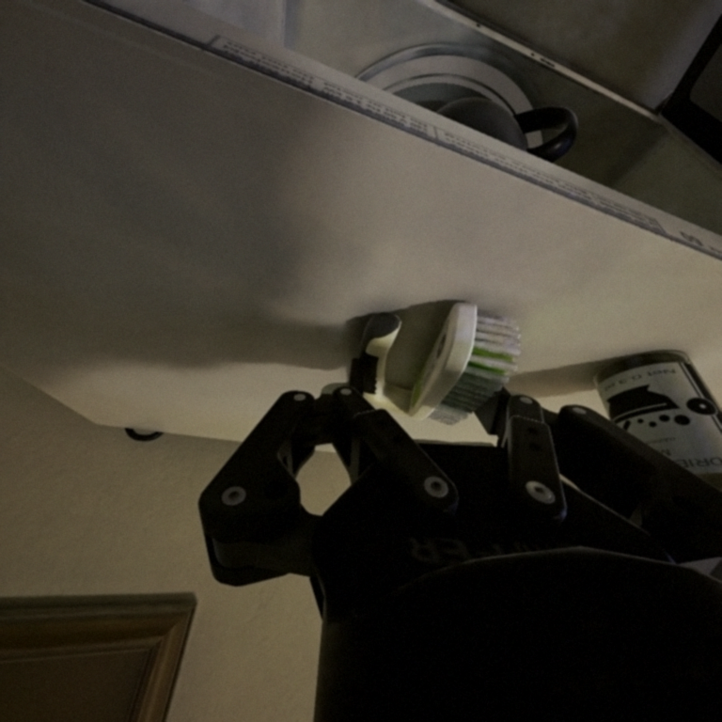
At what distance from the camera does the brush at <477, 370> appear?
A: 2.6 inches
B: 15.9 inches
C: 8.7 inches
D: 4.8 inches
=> D
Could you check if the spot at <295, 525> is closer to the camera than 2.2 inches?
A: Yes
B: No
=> B
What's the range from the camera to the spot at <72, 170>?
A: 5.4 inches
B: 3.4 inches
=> B
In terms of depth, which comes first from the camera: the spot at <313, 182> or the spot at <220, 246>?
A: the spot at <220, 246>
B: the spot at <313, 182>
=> B
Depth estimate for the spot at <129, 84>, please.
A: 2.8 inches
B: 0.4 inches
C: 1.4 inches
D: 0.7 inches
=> A
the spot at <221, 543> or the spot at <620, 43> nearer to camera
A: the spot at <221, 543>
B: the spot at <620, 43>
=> A
